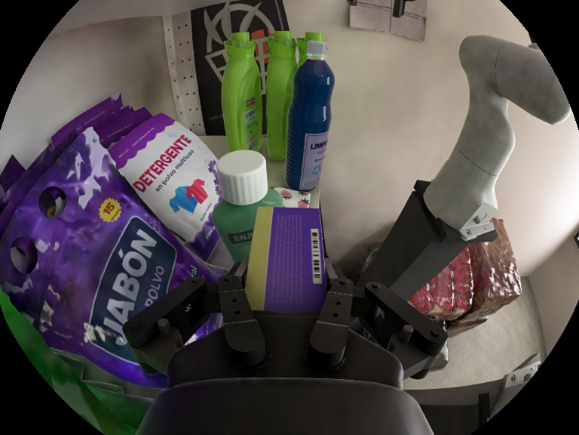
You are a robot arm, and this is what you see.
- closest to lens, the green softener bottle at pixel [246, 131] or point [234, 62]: point [234, 62]
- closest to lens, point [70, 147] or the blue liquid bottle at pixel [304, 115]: point [70, 147]
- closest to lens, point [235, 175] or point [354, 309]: point [354, 309]
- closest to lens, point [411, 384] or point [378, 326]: point [378, 326]
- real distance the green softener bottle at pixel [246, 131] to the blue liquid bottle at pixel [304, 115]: 17.6 centimetres
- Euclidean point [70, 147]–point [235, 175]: 15.9 centimetres
